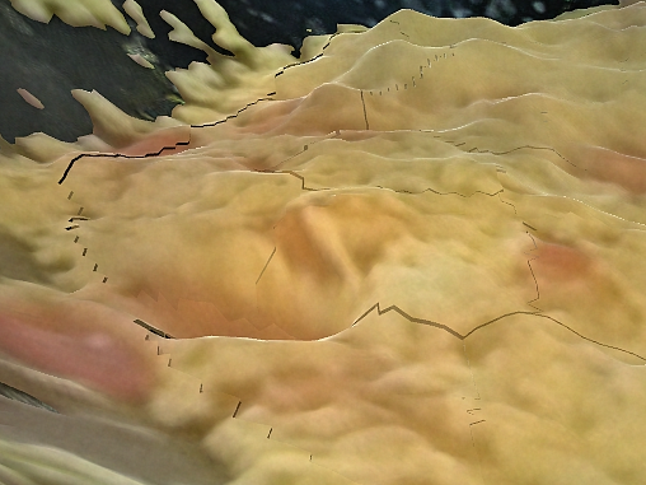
(1) Please report the distance between the lens and the surface at (594,237).
Solution: 23.9 cm
(2) Please determine how far apart the surface at (206,105) and the surface at (205,159) are.
Solution: 8.5 cm
(3) How far is the surface at (382,24) from me, looking through this camera?
Solution: 40.0 cm
(4) What's the straight distance from the surface at (608,330) over to the surface at (594,237)?
Solution: 4.1 cm
(5) Verify: the surface at (24,306) has smaller depth from the camera than the surface at (205,159). (yes/no)
Solution: yes
